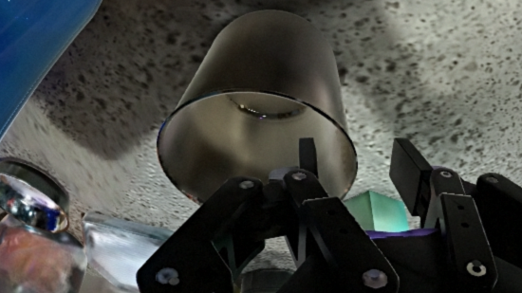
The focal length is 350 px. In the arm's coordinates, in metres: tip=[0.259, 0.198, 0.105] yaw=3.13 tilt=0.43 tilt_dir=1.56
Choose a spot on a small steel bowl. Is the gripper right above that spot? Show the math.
Small steel bowl: pixel (38, 210)
Spot straight below the gripper: (338, 70)
Offset right in the image ≈ -0.340 m
Offset up in the image ≈ -0.189 m
Image right, in the arm's axes = (cos(yaw), sin(yaw)) = (cos(3.13), sin(3.13)) = (-1.000, 0.012)
Image up, in the arm's axes = (-sin(yaw), cos(yaw)) = (-0.012, -1.000)
Move = offset right × image right + offset up × image up = -0.340 × (-1.000, 0.012) + (-0.189) × (-0.012, -1.000) = (0.342, 0.185) m
Target = tip + move = (0.259, 0.198) + (0.342, 0.185) = (0.601, 0.383) m
Length of the move = √(0.342² + 0.185²) = 0.389 m
Lined up (within 0.02 m)? 0.389 ≥ 0.02, so no
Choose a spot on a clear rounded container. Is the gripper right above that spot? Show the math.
Clear rounded container: pixel (40, 285)
Spot straight below the gripper: (338, 70)
Offset right in the image ≈ -0.334 m
Offset up in the image ≈ -0.236 m
Image right, in the arm's axes = (cos(yaw), sin(yaw)) = (cos(3.13), sin(3.13)) = (-1.000, 0.012)
Image up, in the arm's axes = (-sin(yaw), cos(yaw)) = (-0.012, -1.000)
Move = offset right × image right + offset up × image up = -0.334 × (-1.000, 0.012) + (-0.236) × (-0.012, -1.000) = (0.337, 0.232) m
Target = tip + move = (0.259, 0.198) + (0.337, 0.232) = (0.596, 0.430) m
Length of the move = √(0.337² + 0.232²) = 0.409 m
Lined up (within 0.02 m)? 0.409 ≥ 0.02, so no
